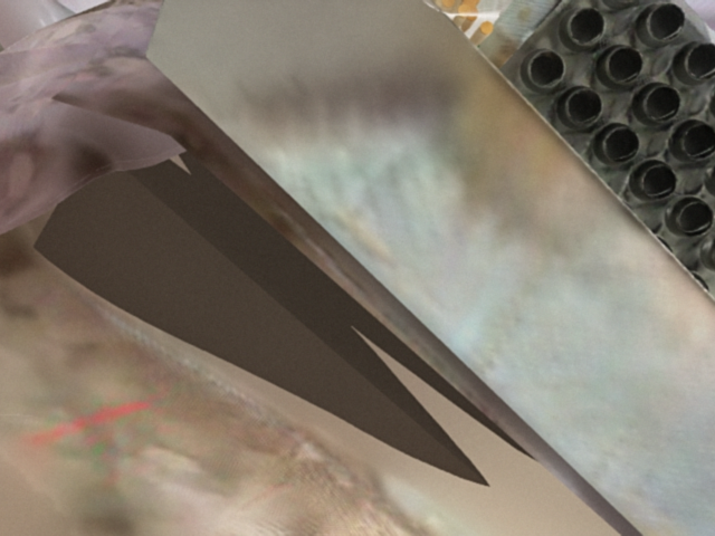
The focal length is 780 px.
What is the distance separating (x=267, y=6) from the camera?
0.233 m

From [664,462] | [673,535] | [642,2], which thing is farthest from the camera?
[642,2]

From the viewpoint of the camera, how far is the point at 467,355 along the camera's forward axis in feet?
0.931

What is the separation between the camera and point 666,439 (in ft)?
0.848

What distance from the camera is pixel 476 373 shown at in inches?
11.32

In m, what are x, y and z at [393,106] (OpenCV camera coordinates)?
(0.011, -0.048, 0.232)

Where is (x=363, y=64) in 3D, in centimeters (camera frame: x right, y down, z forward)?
(0.2, -6.0, 22.8)

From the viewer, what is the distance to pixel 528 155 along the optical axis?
219 millimetres

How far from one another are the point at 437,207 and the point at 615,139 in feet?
0.399

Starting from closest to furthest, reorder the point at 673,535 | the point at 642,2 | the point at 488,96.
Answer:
1. the point at 488,96
2. the point at 673,535
3. the point at 642,2

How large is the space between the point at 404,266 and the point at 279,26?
0.297 ft

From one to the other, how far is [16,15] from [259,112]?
426mm

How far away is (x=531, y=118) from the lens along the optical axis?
211 mm

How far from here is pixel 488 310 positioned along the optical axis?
264 millimetres

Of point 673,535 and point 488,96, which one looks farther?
point 673,535

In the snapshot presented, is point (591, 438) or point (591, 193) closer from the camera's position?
point (591, 193)

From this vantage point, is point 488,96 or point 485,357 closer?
point 488,96

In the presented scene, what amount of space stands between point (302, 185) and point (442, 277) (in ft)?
0.192

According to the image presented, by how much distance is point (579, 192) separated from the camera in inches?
8.57

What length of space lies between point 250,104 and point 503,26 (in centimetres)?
14.7

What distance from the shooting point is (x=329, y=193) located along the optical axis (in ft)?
0.882

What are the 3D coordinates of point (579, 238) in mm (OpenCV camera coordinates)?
(64, -9, 227)

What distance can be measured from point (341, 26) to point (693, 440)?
0.557 feet
